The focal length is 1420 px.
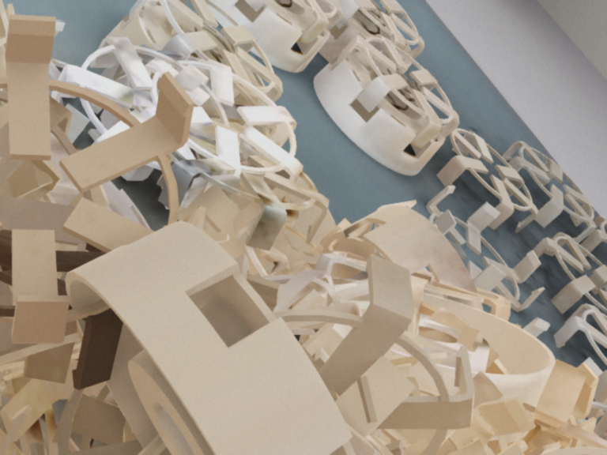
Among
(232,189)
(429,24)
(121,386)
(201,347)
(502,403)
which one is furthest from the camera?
(429,24)

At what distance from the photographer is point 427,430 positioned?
32.0 cm

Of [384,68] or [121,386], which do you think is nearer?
[121,386]

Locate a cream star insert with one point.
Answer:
[539, 174]

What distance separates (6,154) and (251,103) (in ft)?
0.72

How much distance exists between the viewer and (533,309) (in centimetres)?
64.6

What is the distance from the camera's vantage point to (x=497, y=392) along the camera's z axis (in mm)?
352

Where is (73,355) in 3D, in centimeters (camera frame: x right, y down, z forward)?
(-5.1, 2.9, 31.7)

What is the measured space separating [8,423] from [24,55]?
0.08m

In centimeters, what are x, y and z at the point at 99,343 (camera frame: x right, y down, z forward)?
(-3.6, 2.1, 25.4)

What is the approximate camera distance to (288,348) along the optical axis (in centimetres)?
21.2

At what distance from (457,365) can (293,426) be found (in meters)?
0.08

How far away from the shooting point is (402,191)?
2.092ft

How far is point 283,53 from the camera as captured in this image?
25.04 inches

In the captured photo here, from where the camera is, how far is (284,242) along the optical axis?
0.46 meters

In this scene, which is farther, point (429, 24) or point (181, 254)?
point (429, 24)

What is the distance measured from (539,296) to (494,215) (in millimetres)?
44

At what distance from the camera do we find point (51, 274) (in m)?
0.25
